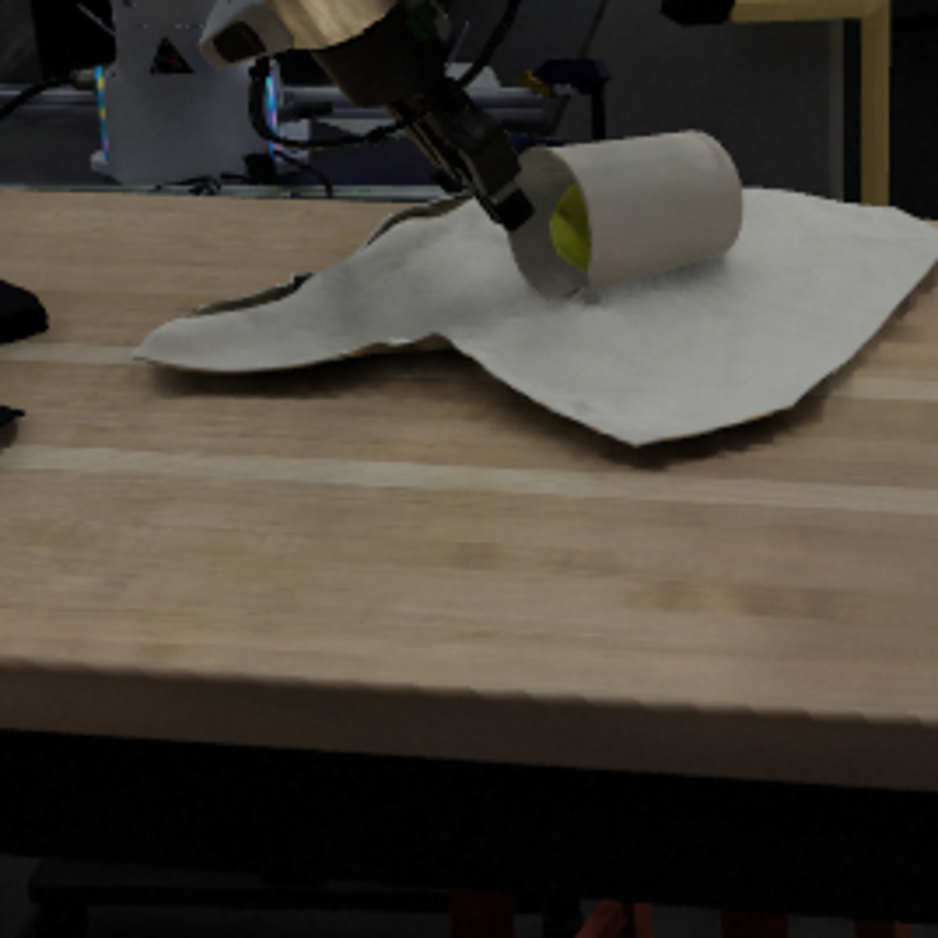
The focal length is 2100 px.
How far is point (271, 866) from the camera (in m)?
0.972
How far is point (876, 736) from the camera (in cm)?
88.5
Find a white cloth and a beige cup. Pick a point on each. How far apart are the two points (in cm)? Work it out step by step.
White cloth: at (757, 337), depth ≈ 123.3 cm
Beige cup: at (659, 229), depth ≈ 125.9 cm
Difference across the image ≈ 8.8 cm
Depth difference = 125.9 − 123.3 = 2.6 cm
Total distance = √(difference across the image² + depth difference²) = √(8.8² + 2.6²) = 9.2 cm
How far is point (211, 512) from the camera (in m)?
1.055
